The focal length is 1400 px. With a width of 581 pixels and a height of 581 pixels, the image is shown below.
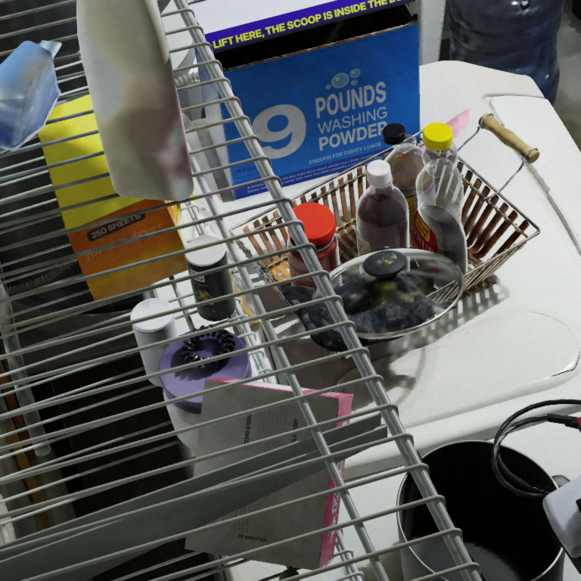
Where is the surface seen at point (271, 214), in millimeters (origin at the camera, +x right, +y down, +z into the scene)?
(-27, -107, 1979)

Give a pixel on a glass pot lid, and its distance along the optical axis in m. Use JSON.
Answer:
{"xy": [377, 308], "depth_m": 1.680}

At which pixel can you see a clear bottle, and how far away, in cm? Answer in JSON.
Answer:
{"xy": [379, 229], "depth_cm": 178.4}

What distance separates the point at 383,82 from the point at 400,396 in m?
0.46

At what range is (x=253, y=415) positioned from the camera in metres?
1.21

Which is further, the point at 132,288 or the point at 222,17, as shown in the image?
the point at 222,17

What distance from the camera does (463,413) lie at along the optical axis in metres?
1.72

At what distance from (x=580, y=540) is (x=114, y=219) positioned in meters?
0.55

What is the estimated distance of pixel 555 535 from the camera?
61.82 inches

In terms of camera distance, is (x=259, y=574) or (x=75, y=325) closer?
(x=259, y=574)

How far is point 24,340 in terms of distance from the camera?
99.63 inches

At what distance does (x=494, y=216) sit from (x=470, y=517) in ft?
1.41

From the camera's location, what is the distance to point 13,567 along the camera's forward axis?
868 mm

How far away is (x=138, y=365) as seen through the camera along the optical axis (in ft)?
9.88

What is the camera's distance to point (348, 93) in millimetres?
1919

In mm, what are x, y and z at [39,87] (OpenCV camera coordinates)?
(-193, -157, 1080)

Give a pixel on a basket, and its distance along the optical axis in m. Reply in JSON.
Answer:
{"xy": [492, 125], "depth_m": 1.863}

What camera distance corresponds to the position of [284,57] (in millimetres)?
1841

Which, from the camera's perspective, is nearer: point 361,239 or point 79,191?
point 79,191

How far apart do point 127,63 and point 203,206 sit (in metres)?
0.96
